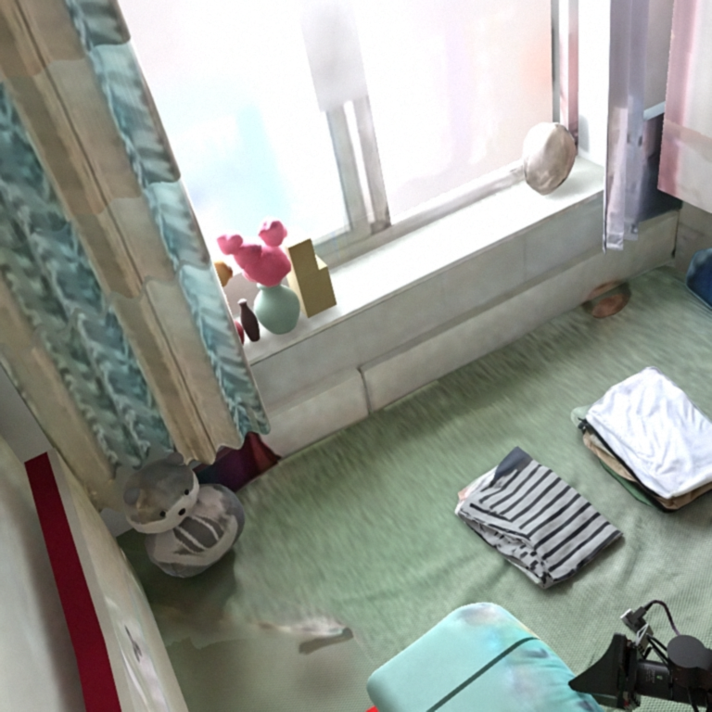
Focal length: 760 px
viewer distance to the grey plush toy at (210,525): 6.2 feet.
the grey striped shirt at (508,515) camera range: 6.3 feet.
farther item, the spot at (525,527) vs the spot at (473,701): The spot at (525,527).
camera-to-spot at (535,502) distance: 6.4 feet.
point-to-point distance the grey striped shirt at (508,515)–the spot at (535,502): 0.3 feet.
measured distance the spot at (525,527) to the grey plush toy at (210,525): 2.5 feet.
